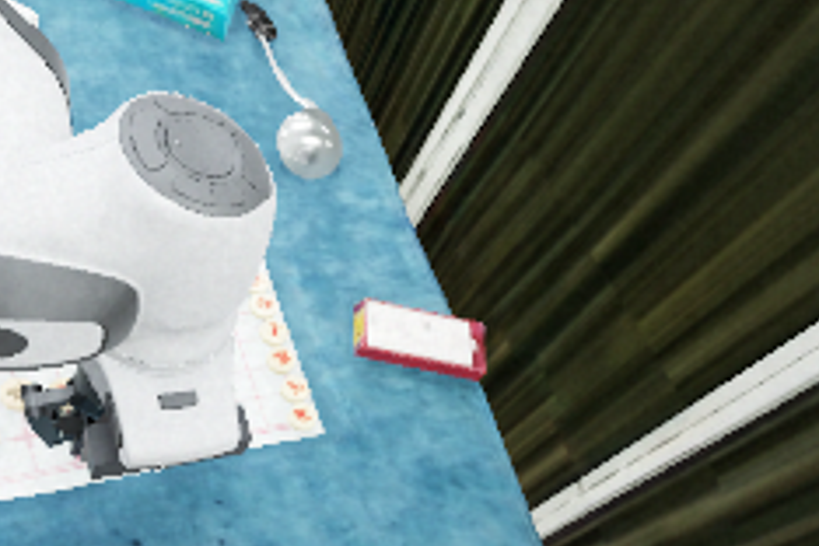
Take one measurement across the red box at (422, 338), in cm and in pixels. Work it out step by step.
True span ≈ 13.6 cm
Edges: (354, 325), (482, 351)
Span in the image = sqrt((482 - 354)^2 + (351 - 325)^2) = 131 px
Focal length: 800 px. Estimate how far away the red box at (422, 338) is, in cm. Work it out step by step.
Distance from the camera = focal length * true span / span in the image = 800 * 13.6 / 131 = 83.1 cm
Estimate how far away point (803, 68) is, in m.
0.60
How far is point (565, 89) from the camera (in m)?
0.77
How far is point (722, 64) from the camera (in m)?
0.65
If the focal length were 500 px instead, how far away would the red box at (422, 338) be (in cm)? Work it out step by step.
Distance from the camera = focal length * true span / span in the image = 500 * 13.6 / 131 = 51.9 cm
